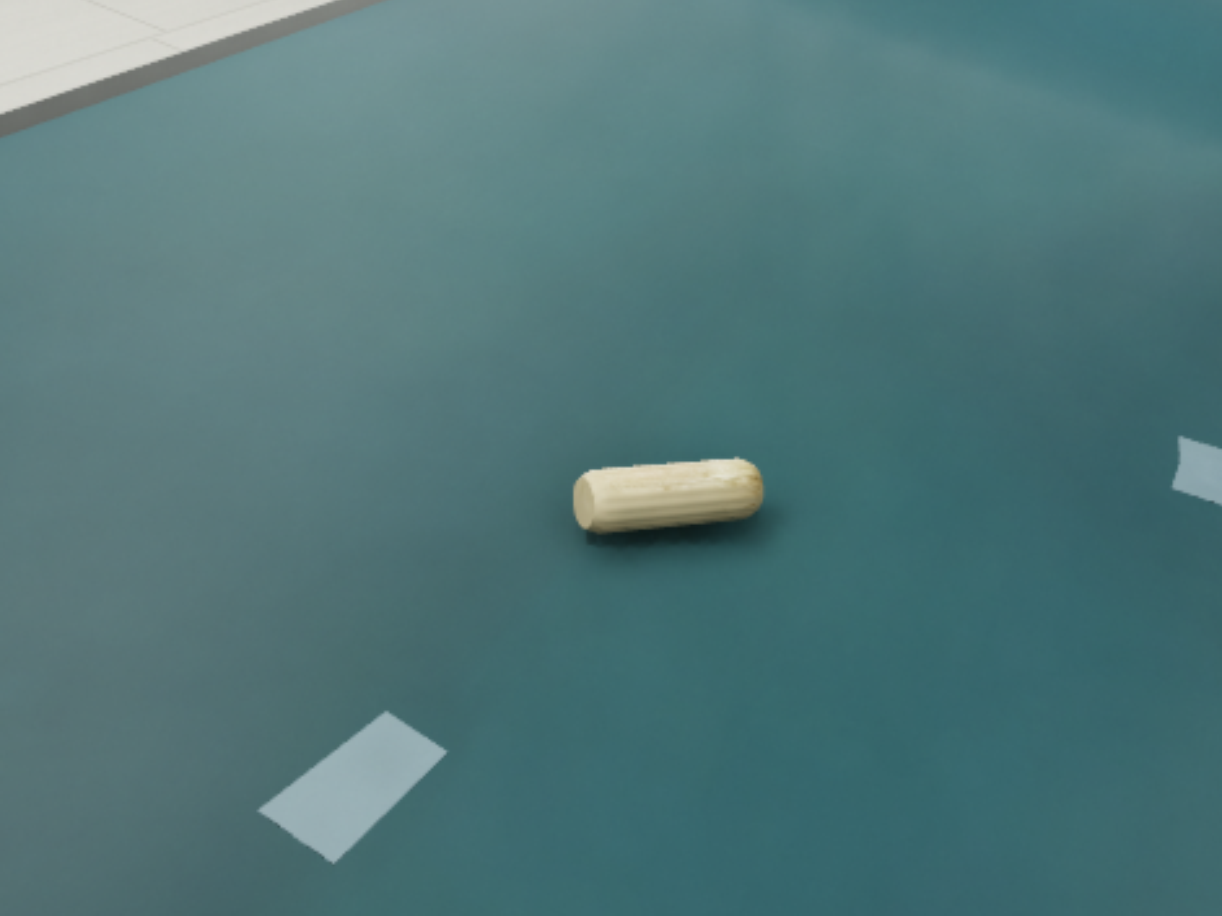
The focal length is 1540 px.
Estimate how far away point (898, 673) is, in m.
0.184
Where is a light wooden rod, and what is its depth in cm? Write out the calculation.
Pixel: (665, 502)
Edge pixels: (573, 504), (762, 485)
Apparent size = sqrt((762 - 573)^2 + (504 - 485)^2) = 190 px
Physical size ≈ 2.5 cm
Distance = focal length * physical size / apparent size = 1540 * 2.5 / 190 = 20.3 cm
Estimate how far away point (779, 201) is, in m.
0.302
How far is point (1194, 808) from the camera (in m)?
0.174
